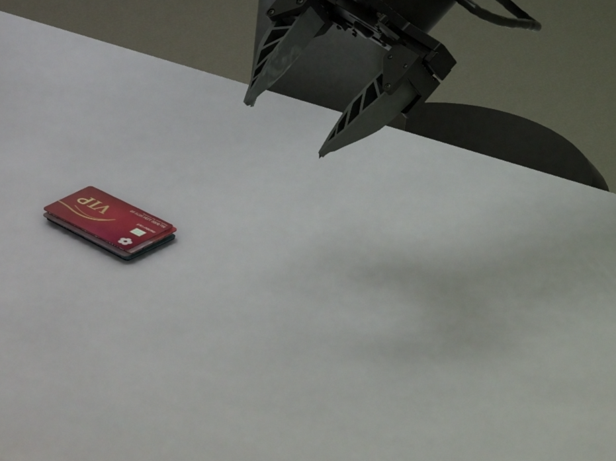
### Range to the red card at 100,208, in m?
1.82 m

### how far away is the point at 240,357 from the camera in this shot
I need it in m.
1.68 m

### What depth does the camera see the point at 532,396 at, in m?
1.67 m

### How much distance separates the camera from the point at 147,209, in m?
1.85 m

